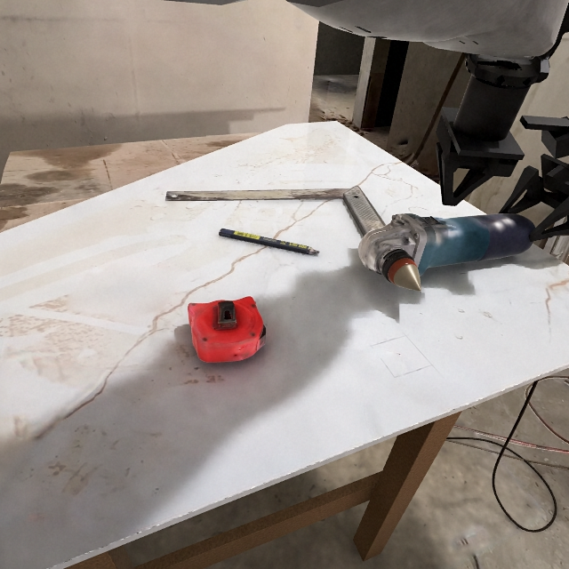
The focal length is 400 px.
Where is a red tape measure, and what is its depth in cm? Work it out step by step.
Location: (214, 332)
Edge pixels: (192, 334), (264, 326)
Apparent size = √((264 - 192)² + (334 - 326)²) = 72 px
Physical size ≈ 7.2 cm
Distance from the camera = focal length × physical size / apparent size = 400 × 7.2 / 72 = 40.0 cm
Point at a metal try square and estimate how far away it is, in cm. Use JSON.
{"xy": [366, 214], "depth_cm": 64.5}
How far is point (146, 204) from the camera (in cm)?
64.9
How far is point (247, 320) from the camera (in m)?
0.40
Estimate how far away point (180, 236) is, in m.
0.58
